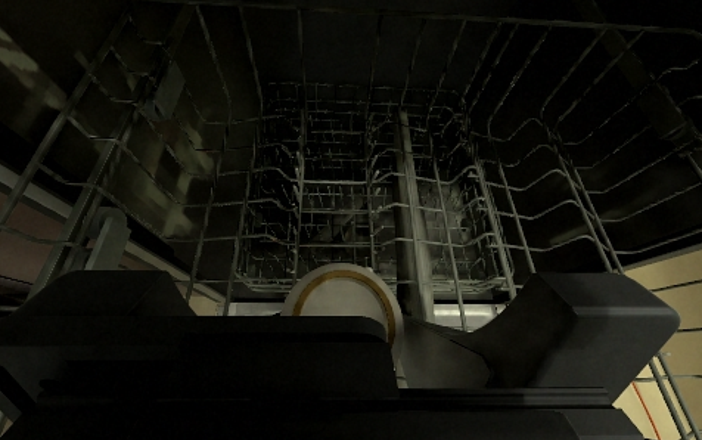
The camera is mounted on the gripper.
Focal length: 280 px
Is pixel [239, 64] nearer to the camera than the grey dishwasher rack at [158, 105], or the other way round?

the grey dishwasher rack at [158, 105]

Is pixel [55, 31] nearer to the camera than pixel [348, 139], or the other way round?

pixel [55, 31]

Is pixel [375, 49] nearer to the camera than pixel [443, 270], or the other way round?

pixel [375, 49]

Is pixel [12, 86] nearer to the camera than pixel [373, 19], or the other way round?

pixel [12, 86]

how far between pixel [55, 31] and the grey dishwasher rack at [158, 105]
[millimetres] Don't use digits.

sixty-seven millimetres

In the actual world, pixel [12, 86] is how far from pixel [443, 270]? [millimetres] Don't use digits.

six hundred sixty-eight millimetres

